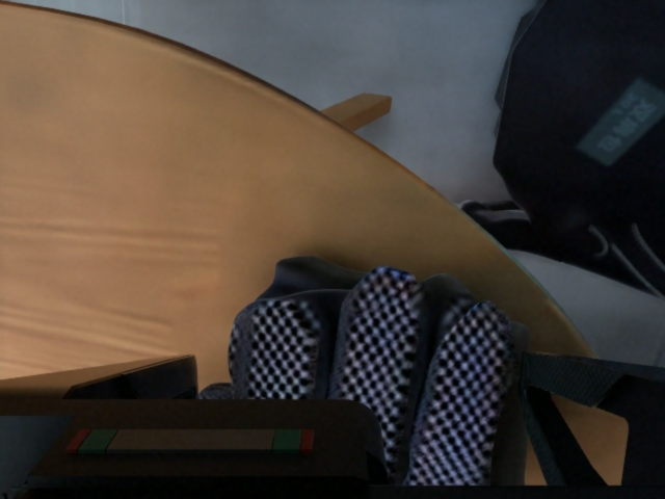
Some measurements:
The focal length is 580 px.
Which one is more distant from the lens: the point at 1,287 or the point at 69,399? -> the point at 1,287
Which one is more distant from the lens: the point at 117,400 or the point at 97,315? -> the point at 97,315
Which one is more distant from the lens: the point at 552,351 or the point at 168,491? -> the point at 552,351
